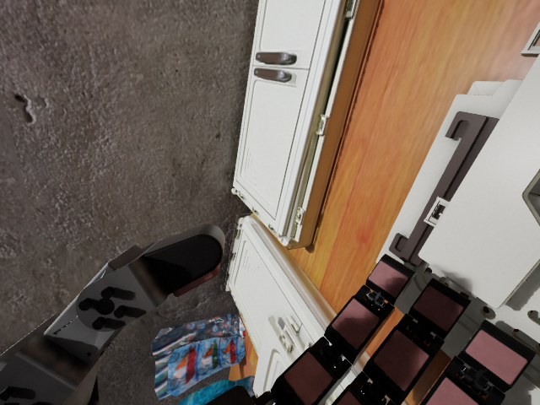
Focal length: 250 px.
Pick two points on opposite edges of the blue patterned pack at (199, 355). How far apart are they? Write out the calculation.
True size ≈ 9.2 cm
Edges: (193, 342), (210, 375)
Apparent size = √((210 - 193)² + (375 - 342)²) = 37 px
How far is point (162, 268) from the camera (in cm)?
9.6
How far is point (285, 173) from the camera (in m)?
0.345
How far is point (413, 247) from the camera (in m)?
0.212
